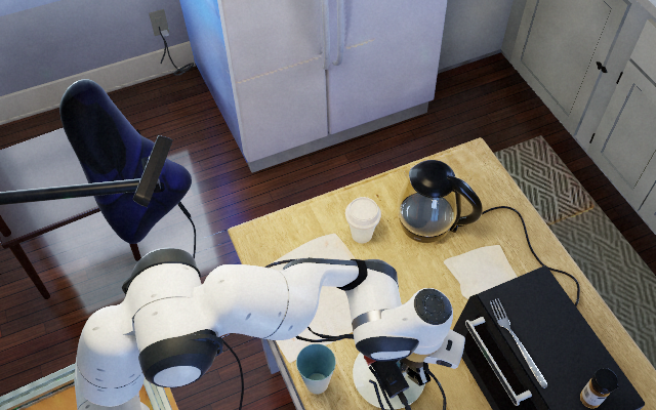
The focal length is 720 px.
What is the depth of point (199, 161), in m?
3.239
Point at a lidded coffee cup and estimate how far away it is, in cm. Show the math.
Pixel: (361, 210)
Edge pixels: (351, 202), (374, 226)
Size in the image = sqrt((374 - 351)^2 + (226 - 202)^2) = 33 px
Actual size: about 8.6 cm
Depth = focal length * actual size / size in the image = 720 * 8.6 / 33 = 187.6 cm
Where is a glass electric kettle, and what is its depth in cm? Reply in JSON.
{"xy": [420, 191], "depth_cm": 176.0}
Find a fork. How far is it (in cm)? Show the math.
Pixel: (537, 374)
Edge pixels: (492, 300), (541, 387)
Size in the image = sqrt((541 - 492)^2 + (387 - 300)^2) = 100 px
Actual size: about 20.5 cm
Depth = focal length * actual size / size in the image = 720 * 20.5 / 100 = 147.6 cm
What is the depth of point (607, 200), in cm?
310.5
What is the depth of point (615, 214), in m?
3.061
